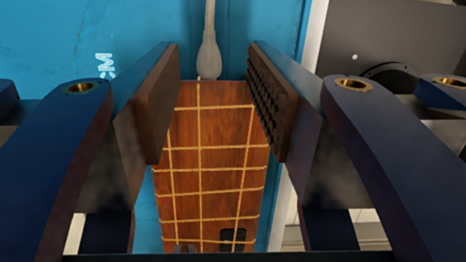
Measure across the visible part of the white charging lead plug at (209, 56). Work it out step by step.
Physical span ≈ 2.2 cm
Opposite edges: (209, 37), (209, 79)
Span in the image = 79 − 37 = 42 px
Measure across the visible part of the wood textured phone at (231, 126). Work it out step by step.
Physical span ≈ 2.9 cm
Opposite edges: (200, 127), (249, 126)
Span in the image = √((249 − 200)² + (127 − 126)²) = 49 px
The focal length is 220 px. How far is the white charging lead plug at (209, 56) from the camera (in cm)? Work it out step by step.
Distance = focal length × physical span / span in the image = 220 × 2.2 / 42 = 11.5 cm
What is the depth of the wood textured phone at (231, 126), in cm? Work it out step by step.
Distance = focal length × physical span / span in the image = 220 × 2.9 / 49 = 13.0 cm
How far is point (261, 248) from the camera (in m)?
0.204
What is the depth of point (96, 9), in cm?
11.4
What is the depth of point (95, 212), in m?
0.047
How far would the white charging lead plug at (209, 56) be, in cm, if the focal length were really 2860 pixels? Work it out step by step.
Distance = focal length × physical span / span in the image = 2860 × 2.2 / 42 = 149.8 cm
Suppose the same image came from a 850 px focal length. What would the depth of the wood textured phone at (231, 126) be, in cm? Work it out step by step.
Distance = focal length × physical span / span in the image = 850 × 2.9 / 49 = 50.3 cm
